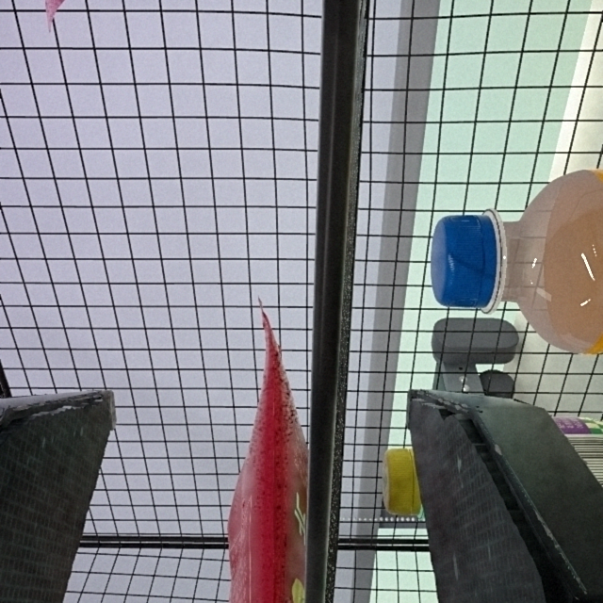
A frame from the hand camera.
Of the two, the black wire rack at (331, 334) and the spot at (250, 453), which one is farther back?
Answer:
the spot at (250, 453)
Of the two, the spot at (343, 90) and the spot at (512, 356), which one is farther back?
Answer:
the spot at (512, 356)
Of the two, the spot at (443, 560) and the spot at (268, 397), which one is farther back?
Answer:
the spot at (268, 397)
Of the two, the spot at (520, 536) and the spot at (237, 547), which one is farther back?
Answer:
the spot at (237, 547)
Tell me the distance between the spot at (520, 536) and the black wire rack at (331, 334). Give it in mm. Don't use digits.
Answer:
thirty-six millimetres
